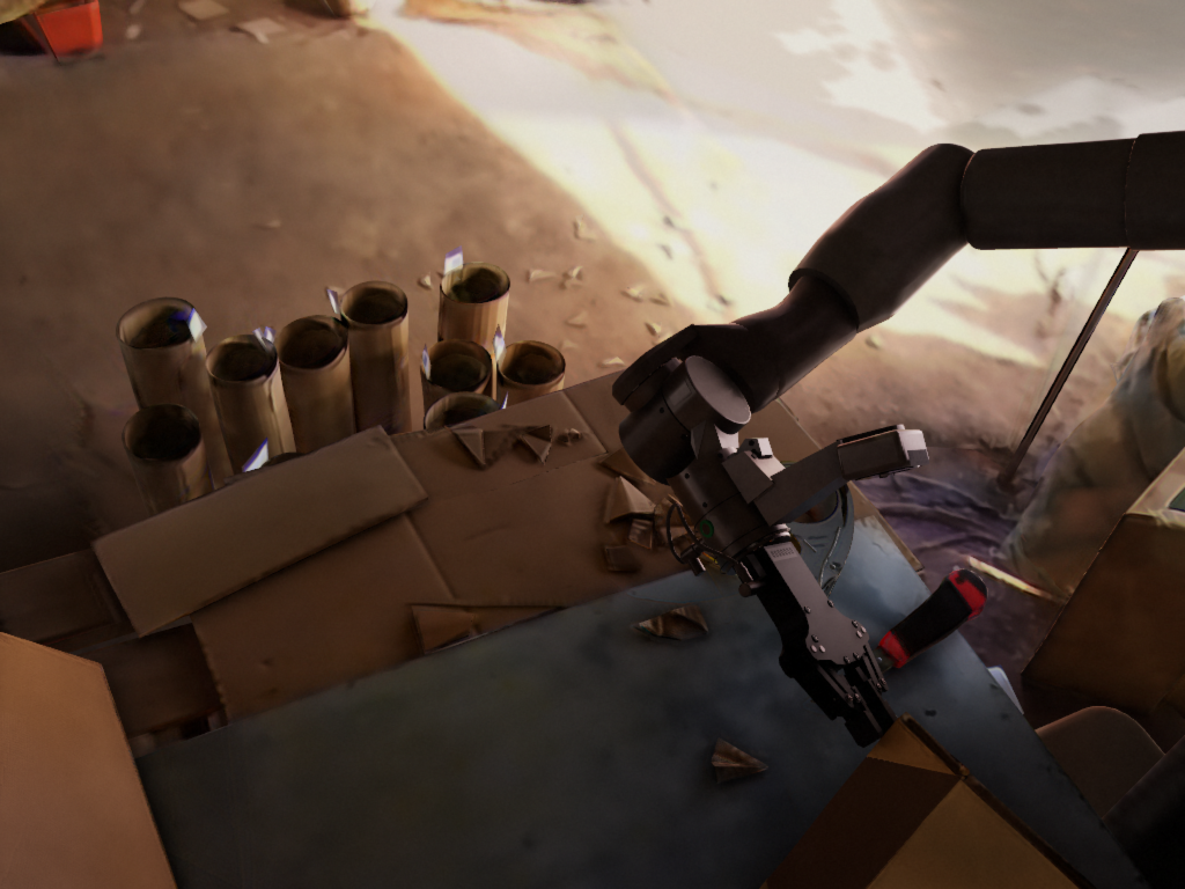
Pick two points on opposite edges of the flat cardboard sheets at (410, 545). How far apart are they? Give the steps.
Physical size ≈ 42.7 cm
Endpoints: (191, 619), (623, 474)
Size in pixels = √((623 - 191)² + (619 - 474)²) = 456 px
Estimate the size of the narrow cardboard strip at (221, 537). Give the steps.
Physical size ≈ 28.7 cm
Endpoints: (113, 590), (399, 453)
Size in pixels = √((399 - 113)² + (590 - 453)²) = 317 px
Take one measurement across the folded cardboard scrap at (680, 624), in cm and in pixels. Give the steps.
Physical size ≈ 5.3 cm
Endpoints: (648, 633), (703, 618)
Size in pixels = √((703 - 648)² + (633 - 618)²) = 57 px
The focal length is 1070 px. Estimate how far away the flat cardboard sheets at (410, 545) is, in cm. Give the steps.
Distance from the camera = focal length · physical size / size in pixels = 1070 · 42.7 / 456 = 100.2 cm
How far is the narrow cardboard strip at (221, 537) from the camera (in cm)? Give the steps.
Distance from the camera = focal length · physical size / size in pixels = 1070 · 28.7 / 317 = 96.9 cm
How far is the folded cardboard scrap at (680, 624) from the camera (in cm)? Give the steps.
Distance from the camera = focal length · physical size / size in pixels = 1070 · 5.3 / 57 = 99.5 cm
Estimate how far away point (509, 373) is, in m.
1.825
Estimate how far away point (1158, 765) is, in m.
1.037
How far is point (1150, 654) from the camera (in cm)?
171.2
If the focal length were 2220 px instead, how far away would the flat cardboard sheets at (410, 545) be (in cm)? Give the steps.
Distance from the camera = focal length · physical size / size in pixels = 2220 · 42.7 / 456 = 207.9 cm
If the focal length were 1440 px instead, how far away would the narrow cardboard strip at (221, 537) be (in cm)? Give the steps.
Distance from the camera = focal length · physical size / size in pixels = 1440 · 28.7 / 317 = 130.4 cm
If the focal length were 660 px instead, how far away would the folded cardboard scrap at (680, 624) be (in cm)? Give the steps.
Distance from the camera = focal length · physical size / size in pixels = 660 · 5.3 / 57 = 61.4 cm
